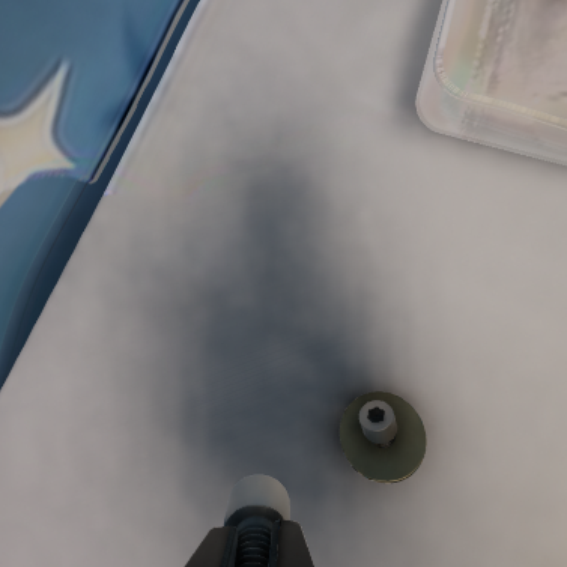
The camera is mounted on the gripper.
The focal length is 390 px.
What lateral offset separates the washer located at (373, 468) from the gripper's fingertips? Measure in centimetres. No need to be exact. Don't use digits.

right by four centimetres

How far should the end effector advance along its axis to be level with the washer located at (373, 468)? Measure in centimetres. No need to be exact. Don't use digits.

seven centimetres

